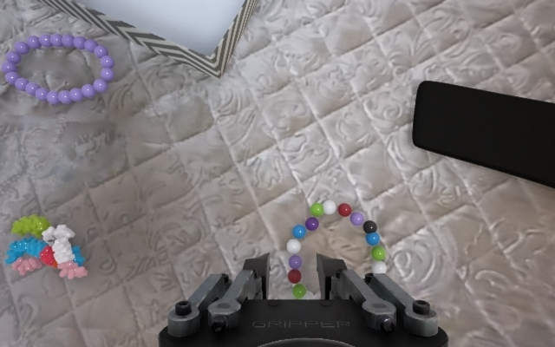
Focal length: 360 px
- hmm, the purple beaded bracelet at 24,49... left of my hand or right?
- Left
- The gripper tips — how far from pixel 36,83, in meters?
- Approx. 0.226 m
- Along the approach direction, how far must the gripper still advance to reach the purple beaded bracelet at 24,49, in meters?
- Approx. 0.044 m
- If I'm looking through this camera, how far away is pixel 479,143, in meters?
- Approx. 0.242 m
- From where the fingers are now, what move reaches pixel 547,114? Give all three directions. [meters]
- 0.175 m to the right, then 0.093 m up, then 0.022 m forward
- Left or right: where is pixel 479,143 relative to the jaws?
- Right
